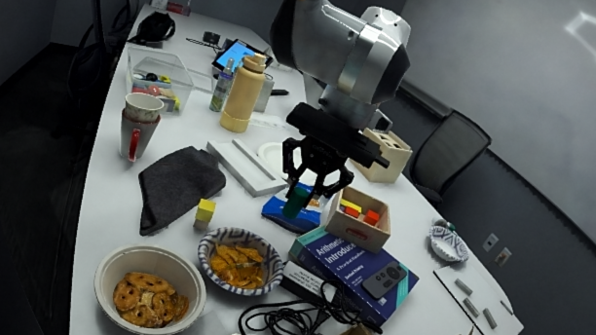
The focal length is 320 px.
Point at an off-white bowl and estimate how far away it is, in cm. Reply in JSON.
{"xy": [161, 256], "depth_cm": 44.2}
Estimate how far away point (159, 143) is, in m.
0.80
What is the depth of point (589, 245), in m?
1.03
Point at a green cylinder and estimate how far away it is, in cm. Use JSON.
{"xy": [288, 211], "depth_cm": 57.0}
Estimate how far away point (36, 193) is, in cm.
133.6
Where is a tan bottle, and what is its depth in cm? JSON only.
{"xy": [242, 112], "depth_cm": 99.0}
